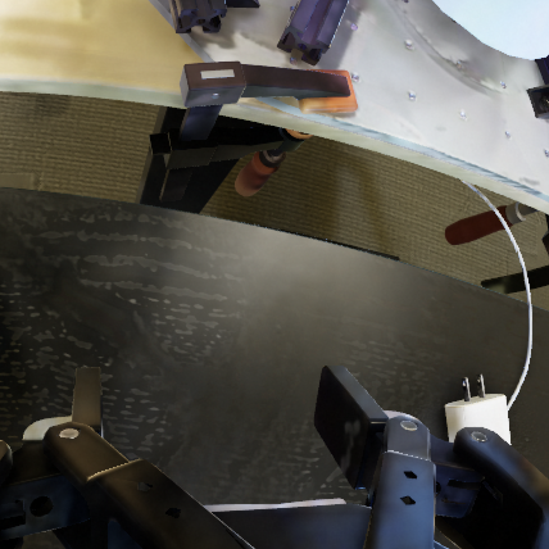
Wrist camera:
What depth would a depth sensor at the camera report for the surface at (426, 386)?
Depth: 0.358 m.
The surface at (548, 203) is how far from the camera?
It's roughly 0.388 m from the lens.
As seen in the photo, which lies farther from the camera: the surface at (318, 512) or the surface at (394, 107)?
That's the surface at (394, 107).
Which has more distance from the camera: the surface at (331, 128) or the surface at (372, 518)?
Farther: the surface at (331, 128)
